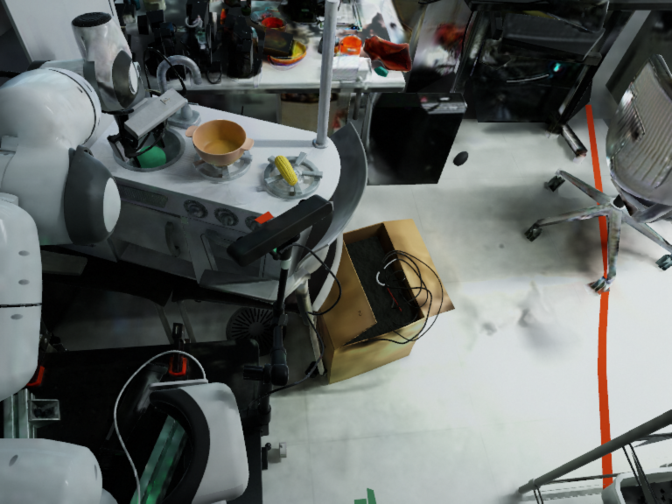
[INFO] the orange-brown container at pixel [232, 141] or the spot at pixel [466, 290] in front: the orange-brown container at pixel [232, 141]
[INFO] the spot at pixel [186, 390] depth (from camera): 80.8 cm
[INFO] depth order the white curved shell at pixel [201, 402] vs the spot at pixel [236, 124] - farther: the spot at pixel [236, 124]
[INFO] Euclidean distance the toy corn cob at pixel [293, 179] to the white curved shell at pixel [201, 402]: 51.9 cm
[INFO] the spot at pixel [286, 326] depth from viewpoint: 191.3 cm
